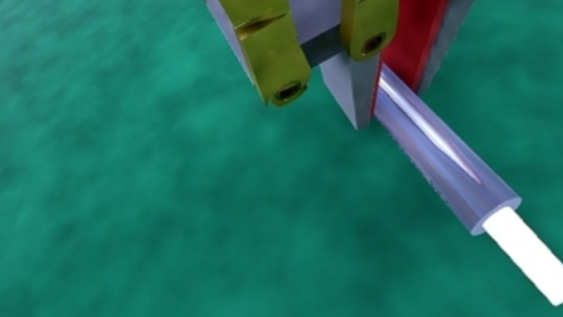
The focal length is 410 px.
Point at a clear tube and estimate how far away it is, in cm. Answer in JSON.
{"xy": [471, 182], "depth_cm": 10.9}
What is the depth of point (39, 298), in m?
0.162
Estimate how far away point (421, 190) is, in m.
0.148
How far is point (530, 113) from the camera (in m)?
0.155
